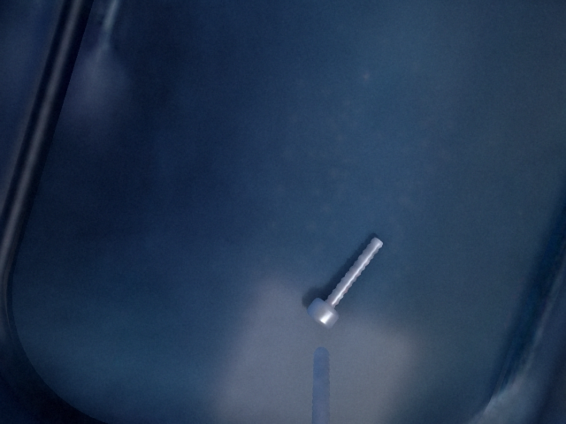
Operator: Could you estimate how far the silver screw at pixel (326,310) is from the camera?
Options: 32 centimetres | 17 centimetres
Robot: 17 centimetres
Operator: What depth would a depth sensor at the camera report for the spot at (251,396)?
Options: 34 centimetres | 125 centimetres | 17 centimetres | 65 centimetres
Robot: 17 centimetres
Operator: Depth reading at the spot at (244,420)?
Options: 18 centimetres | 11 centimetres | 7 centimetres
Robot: 18 centimetres
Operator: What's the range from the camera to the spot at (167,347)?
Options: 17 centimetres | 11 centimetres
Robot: 17 centimetres
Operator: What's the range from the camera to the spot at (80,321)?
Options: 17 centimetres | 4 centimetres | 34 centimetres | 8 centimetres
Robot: 17 centimetres
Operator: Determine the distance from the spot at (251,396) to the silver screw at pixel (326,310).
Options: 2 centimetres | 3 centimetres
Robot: 3 centimetres
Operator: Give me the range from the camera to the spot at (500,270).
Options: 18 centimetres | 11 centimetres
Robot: 18 centimetres
